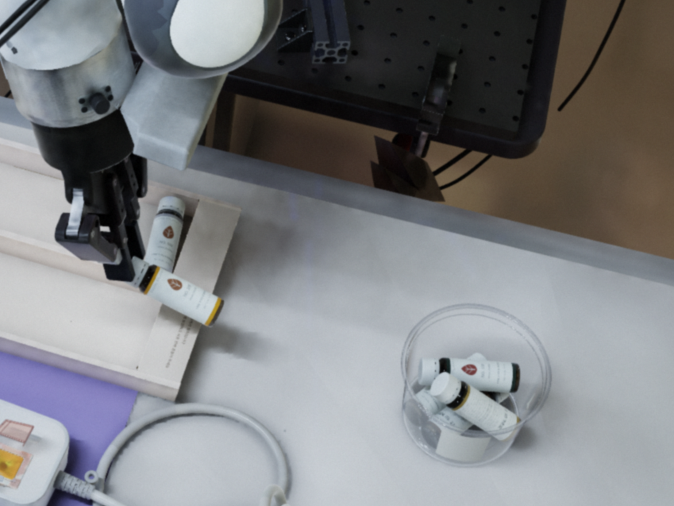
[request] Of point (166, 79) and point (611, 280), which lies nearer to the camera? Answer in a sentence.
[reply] From the camera's viewpoint, the closer of point (166, 79) and point (611, 280) is point (166, 79).
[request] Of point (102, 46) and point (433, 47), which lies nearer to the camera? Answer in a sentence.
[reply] From the camera's viewpoint, the closer of point (102, 46) and point (433, 47) is point (102, 46).
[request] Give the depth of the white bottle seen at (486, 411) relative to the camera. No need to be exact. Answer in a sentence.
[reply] The white bottle seen at (486, 411) lies at roughly 1.6 metres from the camera.
